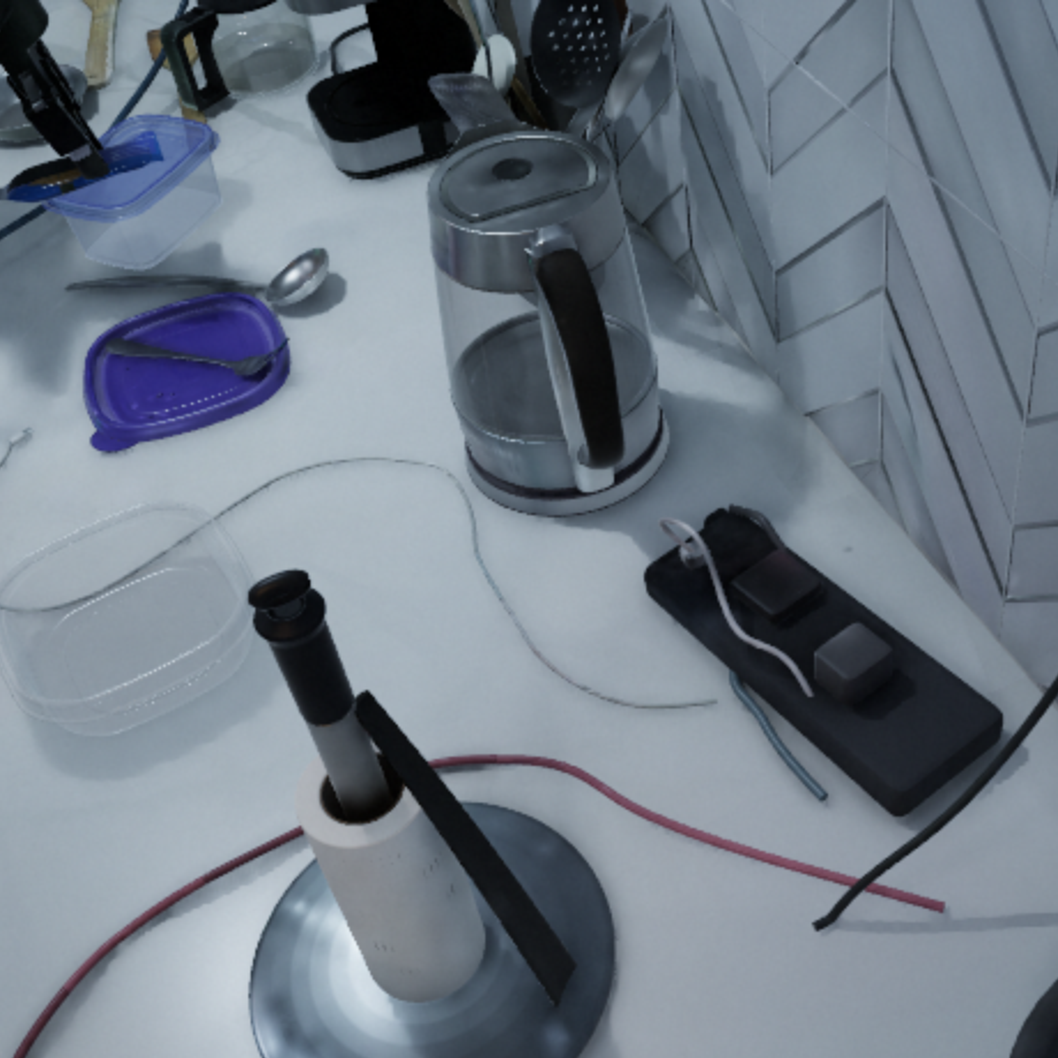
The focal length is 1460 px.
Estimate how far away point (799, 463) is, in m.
1.089
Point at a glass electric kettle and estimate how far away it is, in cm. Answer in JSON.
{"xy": [555, 279], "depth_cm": 91.0}
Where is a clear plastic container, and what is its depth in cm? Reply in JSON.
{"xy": [152, 631], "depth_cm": 103.7}
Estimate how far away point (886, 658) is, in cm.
88.6
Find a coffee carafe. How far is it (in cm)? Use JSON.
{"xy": [270, 54], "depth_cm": 150.8}
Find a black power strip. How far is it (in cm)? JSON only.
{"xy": [803, 626], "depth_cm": 94.2}
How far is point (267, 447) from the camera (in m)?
1.164
